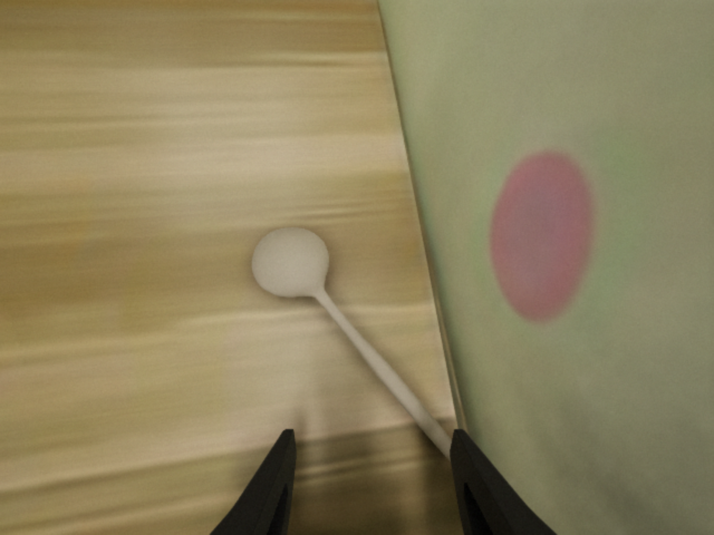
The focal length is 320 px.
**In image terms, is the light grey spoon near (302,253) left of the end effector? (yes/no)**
Yes.

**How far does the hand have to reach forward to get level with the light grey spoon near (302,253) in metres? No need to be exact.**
0.08

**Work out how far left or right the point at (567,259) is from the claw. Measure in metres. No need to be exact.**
0.05 to the right

